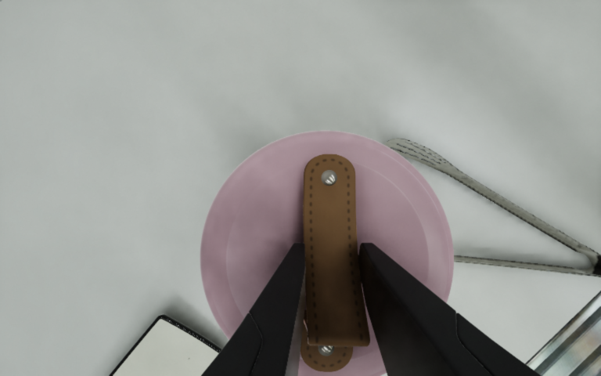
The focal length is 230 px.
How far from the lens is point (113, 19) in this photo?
25.6 cm

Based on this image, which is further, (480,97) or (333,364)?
(480,97)

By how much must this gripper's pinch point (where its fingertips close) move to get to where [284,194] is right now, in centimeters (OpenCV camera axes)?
(-1.6, -2.2, 0.6)

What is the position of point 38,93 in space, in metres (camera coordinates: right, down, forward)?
(-0.295, -0.106, 0.255)

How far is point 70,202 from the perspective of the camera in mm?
253

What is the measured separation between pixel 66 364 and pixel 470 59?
0.564m

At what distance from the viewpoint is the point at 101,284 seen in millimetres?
251

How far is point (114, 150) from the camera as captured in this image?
0.254 metres

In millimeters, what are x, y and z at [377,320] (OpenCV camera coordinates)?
(23, 39, 67)

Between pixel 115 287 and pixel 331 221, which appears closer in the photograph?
pixel 331 221

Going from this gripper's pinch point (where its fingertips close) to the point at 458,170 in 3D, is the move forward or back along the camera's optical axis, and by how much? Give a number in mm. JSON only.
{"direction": "forward", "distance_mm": 140}

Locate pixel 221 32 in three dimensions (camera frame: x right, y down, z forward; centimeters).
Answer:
(-8.9, -17.6, 25.6)

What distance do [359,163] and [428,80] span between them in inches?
9.14

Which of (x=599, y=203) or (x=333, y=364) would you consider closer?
(x=333, y=364)

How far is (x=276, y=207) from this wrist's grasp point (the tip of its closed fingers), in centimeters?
2.7

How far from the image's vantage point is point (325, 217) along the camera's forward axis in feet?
0.283

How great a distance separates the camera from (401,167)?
90 millimetres

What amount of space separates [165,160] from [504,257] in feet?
1.290

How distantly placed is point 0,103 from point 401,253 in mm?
430

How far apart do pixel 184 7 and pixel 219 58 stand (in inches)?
2.79

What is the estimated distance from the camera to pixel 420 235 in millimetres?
90

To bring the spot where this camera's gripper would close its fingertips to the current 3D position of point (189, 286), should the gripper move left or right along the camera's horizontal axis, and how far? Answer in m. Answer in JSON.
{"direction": "left", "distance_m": 0.133}

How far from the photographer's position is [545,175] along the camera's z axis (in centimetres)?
25.3

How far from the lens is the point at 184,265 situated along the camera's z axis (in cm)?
25.1

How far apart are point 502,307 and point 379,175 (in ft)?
0.936
